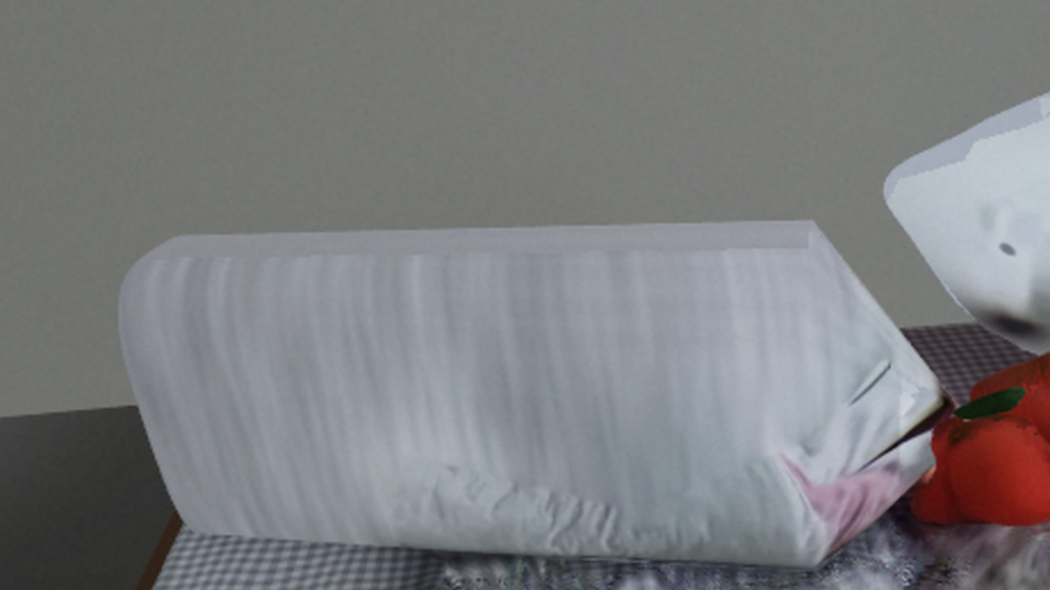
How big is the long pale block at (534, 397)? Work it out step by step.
Physical size ≈ 103.4 cm
Endpoints: (134, 397), (951, 397)
Size in the image = 951 − 134 = 817 px
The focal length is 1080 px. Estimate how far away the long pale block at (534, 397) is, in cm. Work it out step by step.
Depth = focal length × physical size ÷ size in the image = 1080 × 103.4 ÷ 817 = 136.7 cm
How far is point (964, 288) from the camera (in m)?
1.63
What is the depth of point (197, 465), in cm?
143.7
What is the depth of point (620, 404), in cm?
120.8
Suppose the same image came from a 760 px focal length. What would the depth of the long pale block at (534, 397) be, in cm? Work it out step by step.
Depth = focal length × physical size ÷ size in the image = 760 × 103.4 ÷ 817 = 96.2 cm
